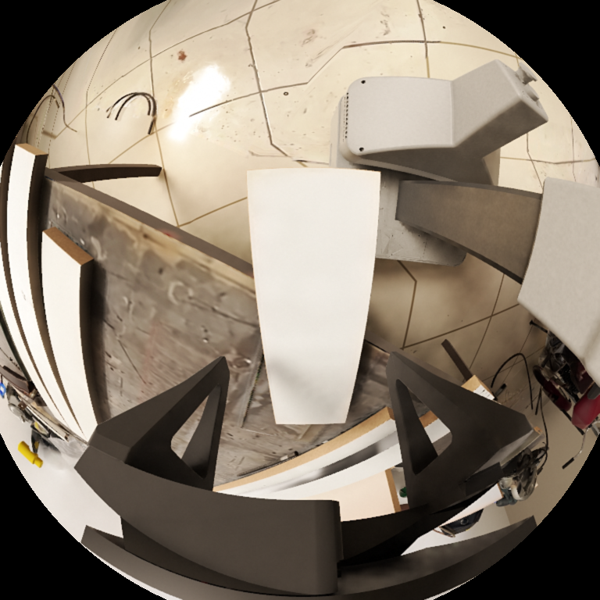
Work out how much farther the surface at <394, 250> lies from the camera than the surface at <359, 253> does. Use cm. Digits only.
=> 53.9
From the camera's point of view, is the surface at <387, 237> more than 40 centimeters away? (yes/no)
=> yes
Which one is closer up, the long white strip near <71, 329> or the surface at <385, 134>?
=> long white strip near <71, 329>
